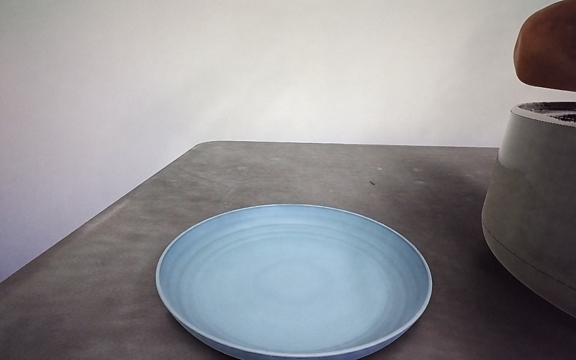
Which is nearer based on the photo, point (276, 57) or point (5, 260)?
point (276, 57)

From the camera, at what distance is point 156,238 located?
33.7 cm

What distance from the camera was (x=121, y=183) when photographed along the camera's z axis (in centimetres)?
82.6

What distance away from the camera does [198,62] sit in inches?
28.83

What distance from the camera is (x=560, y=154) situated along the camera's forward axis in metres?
0.21

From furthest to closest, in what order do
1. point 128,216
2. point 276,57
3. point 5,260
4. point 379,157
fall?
point 5,260 > point 276,57 > point 379,157 > point 128,216

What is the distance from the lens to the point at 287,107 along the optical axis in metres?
0.76

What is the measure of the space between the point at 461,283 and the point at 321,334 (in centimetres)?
13.4

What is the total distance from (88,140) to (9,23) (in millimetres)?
279

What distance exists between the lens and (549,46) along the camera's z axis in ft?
0.68

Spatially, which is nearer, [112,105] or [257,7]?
[257,7]

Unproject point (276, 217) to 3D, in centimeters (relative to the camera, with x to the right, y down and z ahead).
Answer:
(-1.2, 3.9, 34.9)

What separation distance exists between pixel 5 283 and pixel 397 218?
0.37 meters

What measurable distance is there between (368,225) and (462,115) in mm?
555

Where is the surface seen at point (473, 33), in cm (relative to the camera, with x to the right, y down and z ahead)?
(37.8, -29.8, 69.5)

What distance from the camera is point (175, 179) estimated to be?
51.1 centimetres

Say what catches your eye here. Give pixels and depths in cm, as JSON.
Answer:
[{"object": "blue plate", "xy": [297, 253], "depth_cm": 30.6}]

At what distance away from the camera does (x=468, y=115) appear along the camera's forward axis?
745 mm
